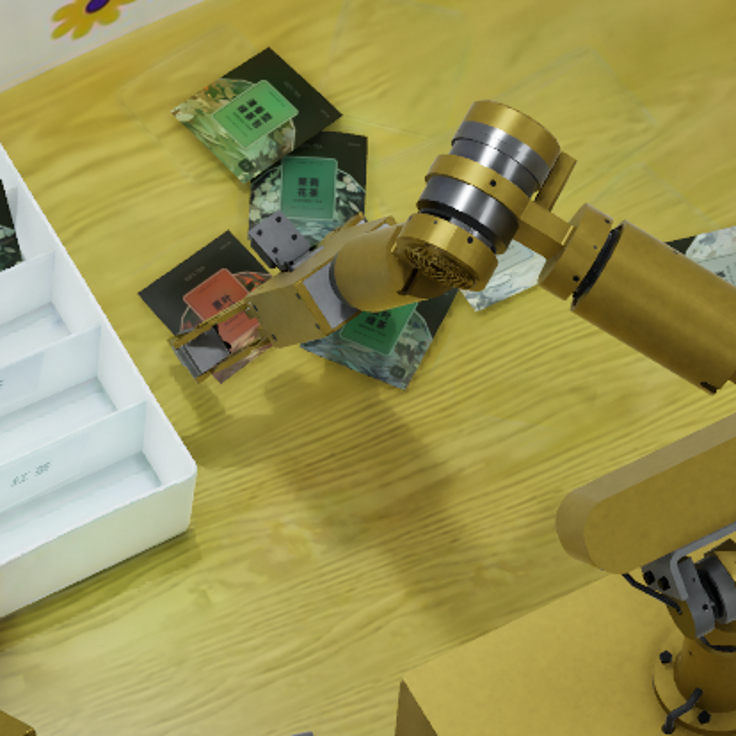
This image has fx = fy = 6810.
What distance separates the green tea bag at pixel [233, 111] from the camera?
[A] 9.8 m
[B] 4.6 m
B
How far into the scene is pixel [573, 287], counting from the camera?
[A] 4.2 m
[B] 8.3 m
A
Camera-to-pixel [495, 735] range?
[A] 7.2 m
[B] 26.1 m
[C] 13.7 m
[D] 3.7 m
D
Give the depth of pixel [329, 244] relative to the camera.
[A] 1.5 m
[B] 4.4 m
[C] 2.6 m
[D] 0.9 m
B
